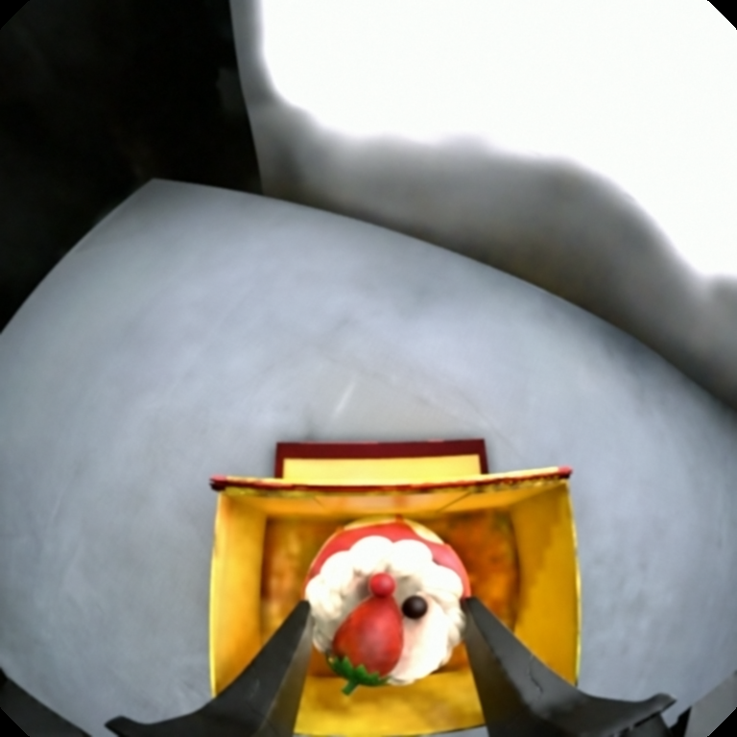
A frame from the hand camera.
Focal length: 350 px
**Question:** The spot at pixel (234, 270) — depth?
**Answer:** Somewhere near 30.1 cm.

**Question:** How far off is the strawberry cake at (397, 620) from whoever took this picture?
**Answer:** It's roughly 8.6 cm from the lens.

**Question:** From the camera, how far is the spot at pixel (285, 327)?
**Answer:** Approximately 26.7 cm.

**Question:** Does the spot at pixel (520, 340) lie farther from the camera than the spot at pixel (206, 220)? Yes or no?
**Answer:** no

